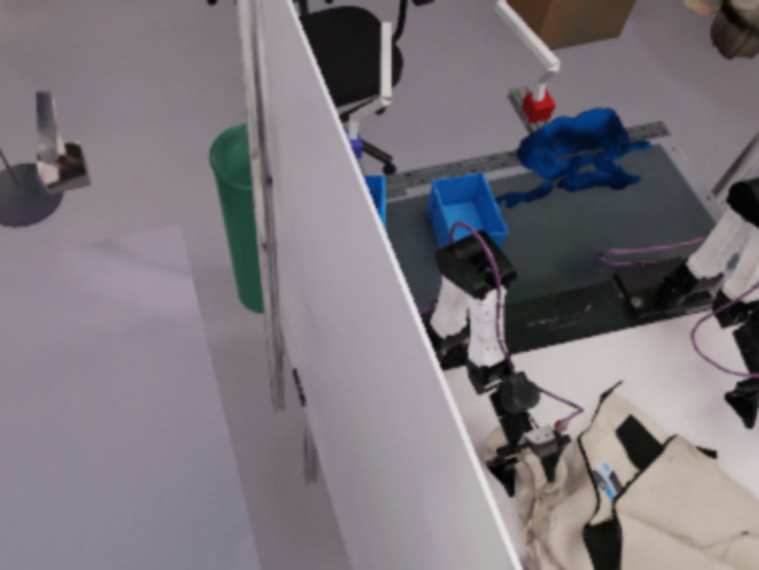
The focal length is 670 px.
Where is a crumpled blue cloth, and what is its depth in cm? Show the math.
Location: (546, 154)
Edges: (521, 163), (649, 142)
Apparent size = √((649 − 521)² + (163 − 142)²) = 130 px
Physical size ≈ 38.4 cm
Depth = focal length × physical size / apparent size = 670 × 38.4 / 130 = 197.9 cm
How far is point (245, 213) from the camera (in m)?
2.02
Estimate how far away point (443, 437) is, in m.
0.59
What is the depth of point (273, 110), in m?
1.07
